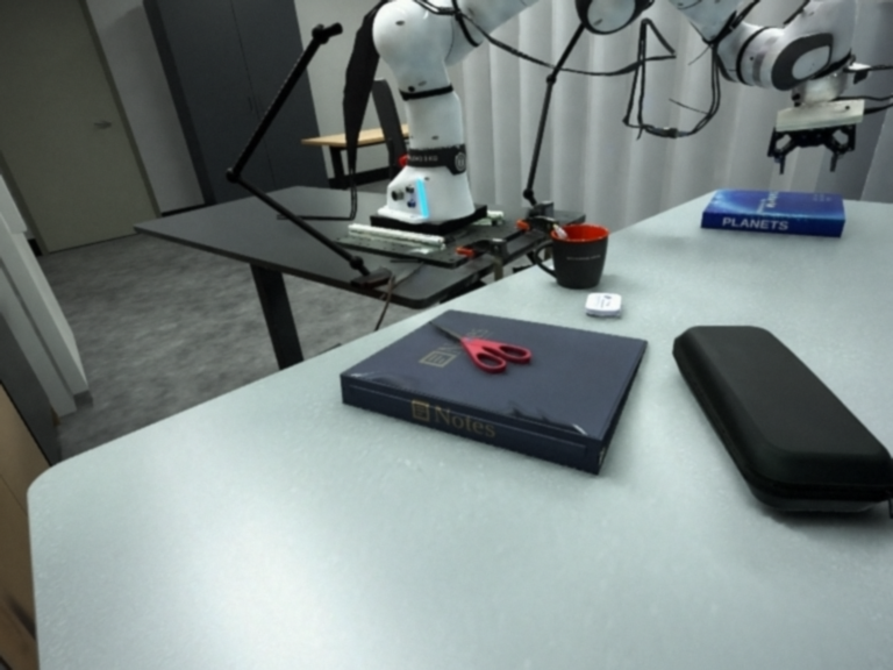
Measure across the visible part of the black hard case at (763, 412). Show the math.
Physical size ≈ 21.6 cm
Edges: (685, 330), (857, 511)
Size in the image = √((857 − 685)² + (511 − 330)²) = 250 px
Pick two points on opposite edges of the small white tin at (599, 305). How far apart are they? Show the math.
Physical size ≈ 4.7 cm
Edges: (586, 304), (620, 307)
Size in the image = √((620 − 586)² + (307 − 304)²) = 34 px
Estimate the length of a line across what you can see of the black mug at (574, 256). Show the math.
Physical size ≈ 11.3 cm
Edges: (533, 251), (605, 260)
Size in the image = √((605 − 533)² + (260 − 251)²) = 73 px
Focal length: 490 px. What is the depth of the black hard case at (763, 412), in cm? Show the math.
Distance = focal length × physical size ÷ size in the image = 490 × 21.6 ÷ 250 = 42.3 cm
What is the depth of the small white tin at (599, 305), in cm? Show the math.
Distance = focal length × physical size ÷ size in the image = 490 × 4.7 ÷ 34 = 67.7 cm
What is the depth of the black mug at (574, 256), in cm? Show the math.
Distance = focal length × physical size ÷ size in the image = 490 × 11.3 ÷ 73 = 75.8 cm
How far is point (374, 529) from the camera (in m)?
0.404
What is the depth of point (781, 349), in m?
0.485
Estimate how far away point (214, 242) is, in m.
1.230
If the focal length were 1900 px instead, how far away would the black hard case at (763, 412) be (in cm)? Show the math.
Distance = focal length × physical size ÷ size in the image = 1900 × 21.6 ÷ 250 = 164.2 cm
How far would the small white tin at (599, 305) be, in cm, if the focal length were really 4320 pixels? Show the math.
Distance = focal length × physical size ÷ size in the image = 4320 × 4.7 ÷ 34 = 597.2 cm
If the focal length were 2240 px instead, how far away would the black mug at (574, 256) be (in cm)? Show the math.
Distance = focal length × physical size ÷ size in the image = 2240 × 11.3 ÷ 73 = 346.7 cm
